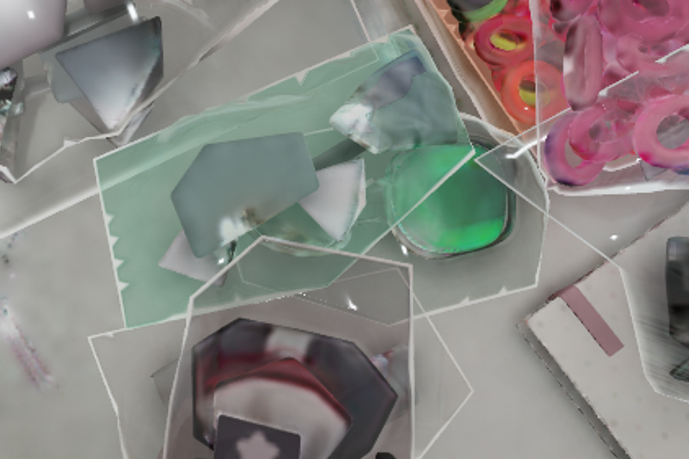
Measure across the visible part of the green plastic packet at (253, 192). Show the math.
Real size ≈ 12.0 cm
Edges: (111, 251), (457, 110)
Size in the image = √((457 - 111)² + (251 - 110)²) = 374 px
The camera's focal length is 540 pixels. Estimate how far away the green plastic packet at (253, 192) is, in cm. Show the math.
Distance from the camera = focal length × real size / size in the image = 540 × 12.0 / 374 = 17.3 cm
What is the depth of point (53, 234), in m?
0.203
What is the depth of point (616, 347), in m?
0.184
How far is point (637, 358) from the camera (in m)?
0.184
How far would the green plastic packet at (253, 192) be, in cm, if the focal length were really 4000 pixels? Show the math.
Distance from the camera = focal length × real size / size in the image = 4000 × 12.0 / 374 = 128.3 cm
